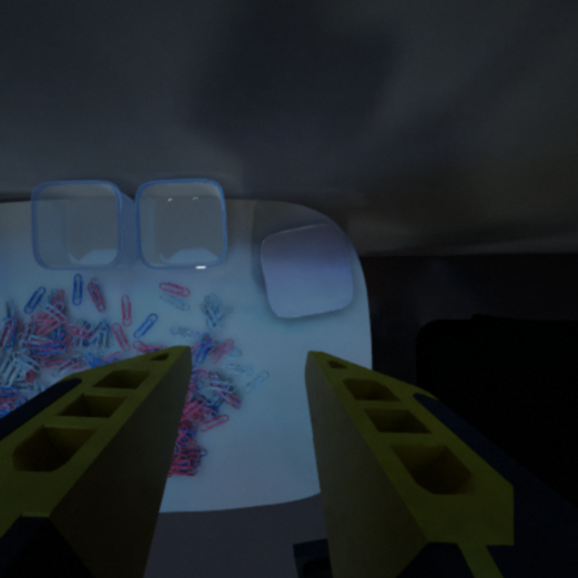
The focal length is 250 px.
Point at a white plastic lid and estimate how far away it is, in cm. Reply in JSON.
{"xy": [305, 266], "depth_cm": 23.1}
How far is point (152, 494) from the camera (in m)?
0.067
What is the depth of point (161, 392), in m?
0.068
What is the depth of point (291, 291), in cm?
23.1
